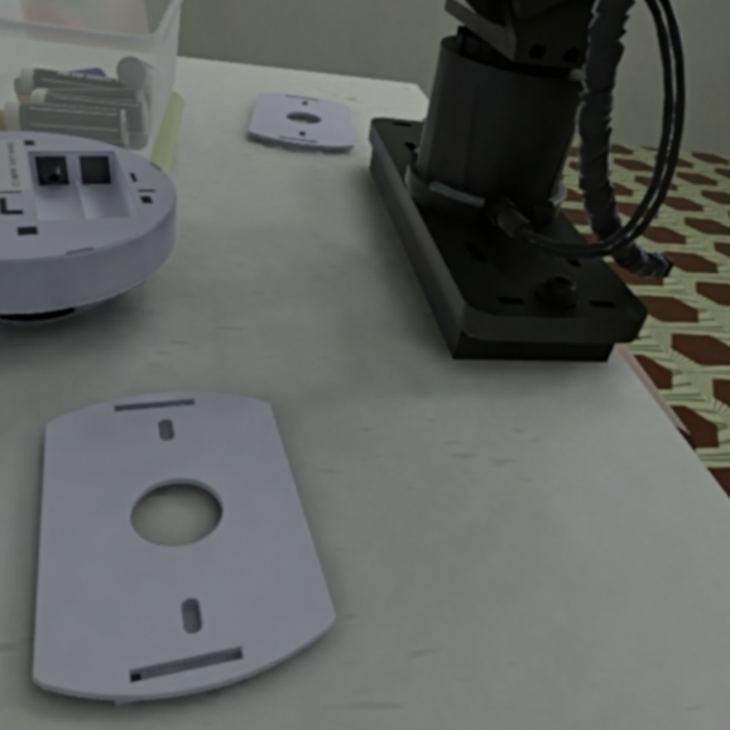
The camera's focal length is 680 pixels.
I want to know how far the pale lavender smoke detector at column 76, row 226 is from the camera. Give it in mm. Write numbers in words.

Two hundred two millimetres

I want to know how far the pale lavender base plate at column 87, row 533 is from the camera. Give it in mm. Write numbers in words.

One hundred fifty-seven millimetres

I want to know how far the surface at column 565, row 110 is from the camera. Give it in mm. Write numbers in words.

Two hundred sixty millimetres

I want to know how far the surface at column 162, row 359 is from the camera. Give it in mm. Write numbers in words.

Two hundred twenty-one millimetres

I want to know how far the surface at column 29, row 630 is from the camera. Give it in mm. Write numbers in words.

One hundred forty-one millimetres

I want to know how far the surface at column 325, row 197 is from the camera. Give it in mm. Write numbers in words.

Three hundred forty-five millimetres

